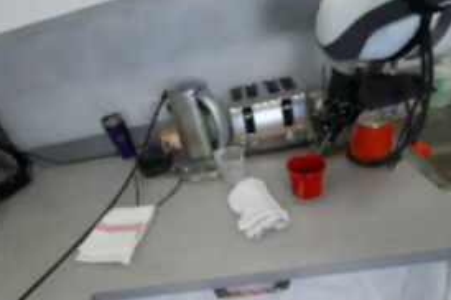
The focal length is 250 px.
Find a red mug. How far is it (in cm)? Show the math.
Pixel: (313, 168)
Endpoints: (304, 155), (312, 199)
Span in pixels = sqrt((312 - 304)^2 + (199 - 155)^2) = 45 px
Physical span ≈ 11.5 cm
Distance from the camera = focal length * physical span / span in pixels = 250 * 11.5 / 45 = 63.9 cm
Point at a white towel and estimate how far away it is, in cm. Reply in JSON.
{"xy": [264, 210], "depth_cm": 56.9}
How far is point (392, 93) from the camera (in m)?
0.391
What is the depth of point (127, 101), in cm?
98.8
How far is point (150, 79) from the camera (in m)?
0.941
